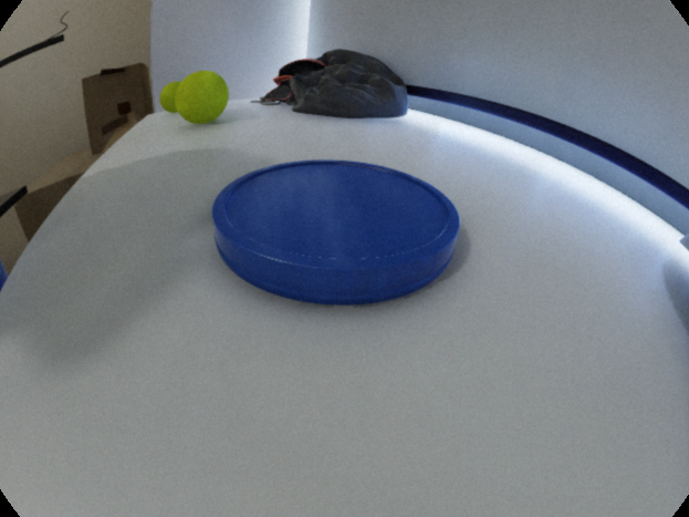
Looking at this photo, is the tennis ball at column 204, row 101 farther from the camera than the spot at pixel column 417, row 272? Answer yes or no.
Yes.
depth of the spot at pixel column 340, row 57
42.5 cm.
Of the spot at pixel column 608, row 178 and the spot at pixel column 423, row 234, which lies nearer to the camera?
The spot at pixel column 423, row 234.
